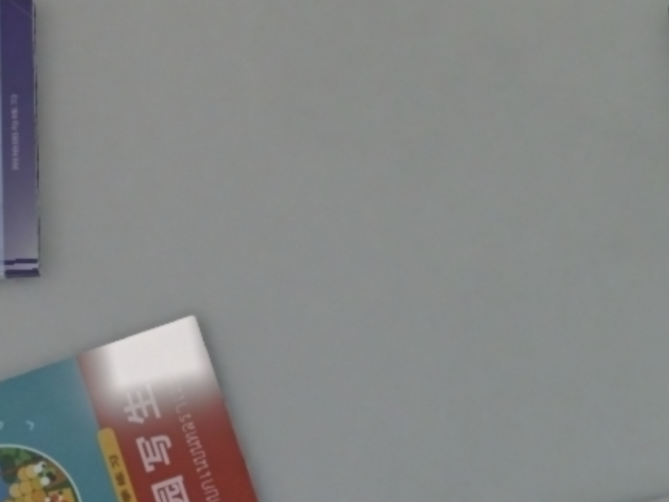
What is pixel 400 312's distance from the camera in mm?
2951

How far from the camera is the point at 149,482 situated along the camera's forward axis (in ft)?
9.591

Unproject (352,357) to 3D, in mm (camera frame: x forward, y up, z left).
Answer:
(2945, -66, -11)

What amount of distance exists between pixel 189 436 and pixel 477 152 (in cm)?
25.7

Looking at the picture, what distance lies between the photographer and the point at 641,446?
2.914m

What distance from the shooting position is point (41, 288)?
297.4 centimetres

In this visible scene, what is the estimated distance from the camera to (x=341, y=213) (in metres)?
2.974

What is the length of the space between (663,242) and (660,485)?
0.514 feet

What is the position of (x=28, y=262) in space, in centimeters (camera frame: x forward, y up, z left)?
(296.7, -0.7, 19.2)

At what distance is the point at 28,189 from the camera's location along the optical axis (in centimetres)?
298.1

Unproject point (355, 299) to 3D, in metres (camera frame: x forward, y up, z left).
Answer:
(2.956, -0.031, -0.013)

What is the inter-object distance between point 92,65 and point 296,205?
163mm

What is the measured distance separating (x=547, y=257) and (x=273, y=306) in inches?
6.85

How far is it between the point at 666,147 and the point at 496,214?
0.378 ft

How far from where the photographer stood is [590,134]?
297.7 cm

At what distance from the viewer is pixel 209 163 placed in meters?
2.990

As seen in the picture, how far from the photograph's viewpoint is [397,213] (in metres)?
2.971
